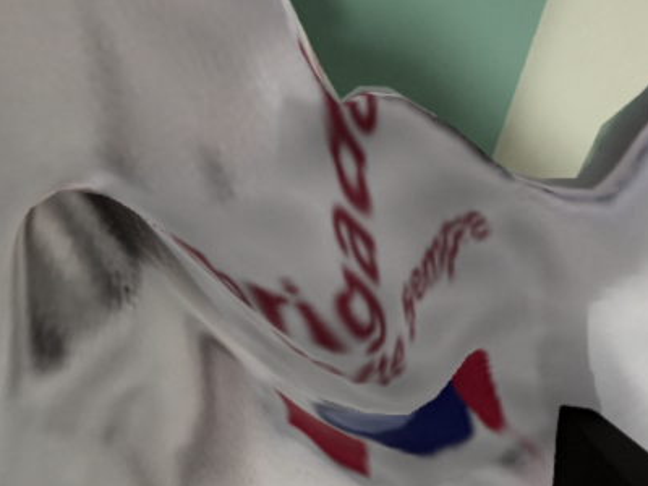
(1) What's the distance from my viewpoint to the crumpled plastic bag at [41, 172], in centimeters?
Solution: The crumpled plastic bag at [41, 172] sits about 7.5cm away.
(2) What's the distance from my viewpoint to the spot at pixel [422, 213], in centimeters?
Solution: The spot at pixel [422, 213] sits about 9.1cm away.
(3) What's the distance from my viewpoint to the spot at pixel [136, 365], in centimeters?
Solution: The spot at pixel [136, 365] sits about 10.7cm away.
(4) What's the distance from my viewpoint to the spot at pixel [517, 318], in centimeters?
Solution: The spot at pixel [517, 318] sits about 10.0cm away.
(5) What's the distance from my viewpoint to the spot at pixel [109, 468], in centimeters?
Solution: The spot at pixel [109, 468] sits about 10.7cm away.
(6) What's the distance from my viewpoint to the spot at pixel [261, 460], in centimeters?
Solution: The spot at pixel [261, 460] sits about 12.2cm away.
